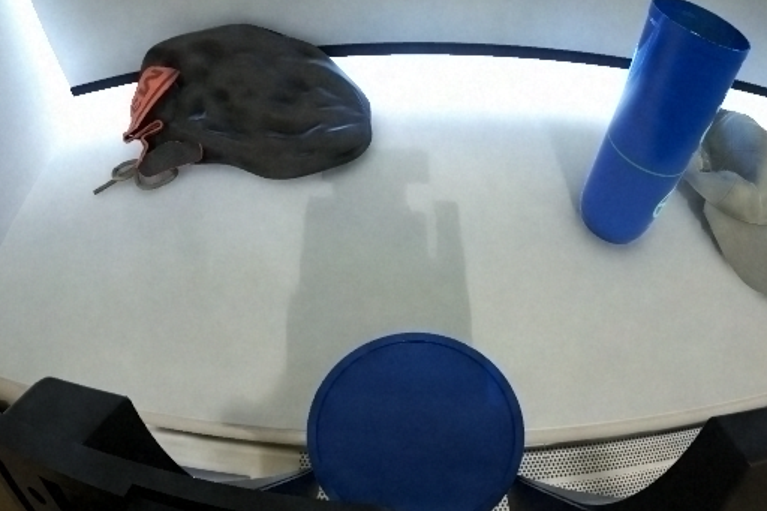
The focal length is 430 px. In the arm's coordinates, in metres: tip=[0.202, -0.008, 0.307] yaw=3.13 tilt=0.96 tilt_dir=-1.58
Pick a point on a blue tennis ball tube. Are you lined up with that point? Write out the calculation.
Blue tennis ball tube: at (673, 86)
Where the gripper would land, going straight down: (410, 503)
Offset right in the image ≈ 0.159 m
Offset up in the image ≈ 0.213 m
Image right, in the arm's axes = (cos(yaw), sin(yaw)) = (cos(3.13), sin(3.13)) = (-1.000, 0.012)
Image up, in the arm's axes = (-sin(yaw), cos(yaw)) = (-0.012, -1.000)
Move = offset right * image right + offset up * image up = 0.159 * (-1.000, 0.012) + 0.213 * (-0.012, -1.000) = (-0.162, -0.211) m
Target = tip + move = (0.202, -0.008) + (-0.162, -0.211) = (0.040, -0.219) m
Length of the move = sqrt((-0.162)^2 + (-0.211)^2) = 0.266 m
Lined up (within 0.02 m)? 0.266 >= 0.02, so no
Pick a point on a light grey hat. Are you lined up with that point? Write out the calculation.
Light grey hat: at (736, 212)
Where the gripper would land, going straight down: (410, 503)
Offset right in the image ≈ 0.316 m
Offset up in the image ≈ 0.233 m
Image right, in the arm's axes = (cos(yaw), sin(yaw)) = (cos(3.13), sin(3.13)) = (-1.000, 0.012)
Image up, in the arm's axes = (-sin(yaw), cos(yaw)) = (-0.012, -1.000)
Move = offset right * image right + offset up * image up = 0.316 * (-1.000, 0.012) + 0.233 * (-0.012, -1.000) = (-0.319, -0.229) m
Target = tip + move = (0.202, -0.008) + (-0.319, -0.229) = (-0.117, -0.237) m
Length of the move = sqrt((-0.319)^2 + (-0.229)^2) = 0.393 m
Lined up (within 0.02 m)? 0.393 >= 0.02, so no
